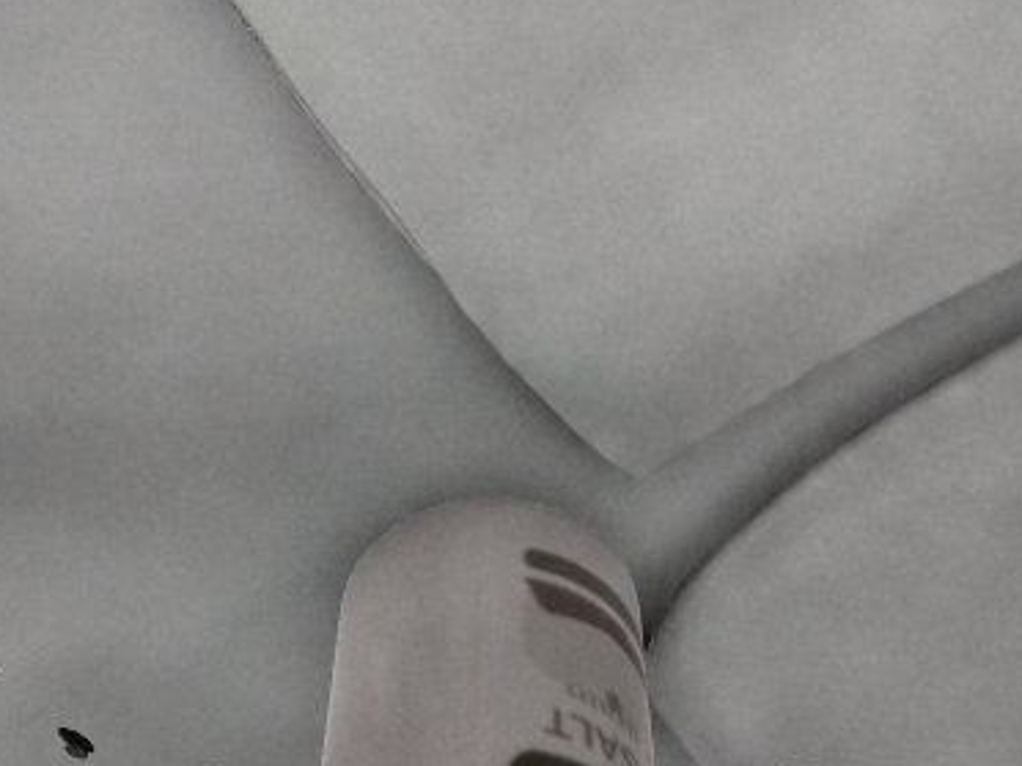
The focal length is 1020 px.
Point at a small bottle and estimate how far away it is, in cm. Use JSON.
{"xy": [484, 687], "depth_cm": 11.0}
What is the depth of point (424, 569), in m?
0.128
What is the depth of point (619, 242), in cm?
11.6
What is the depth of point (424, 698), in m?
0.111
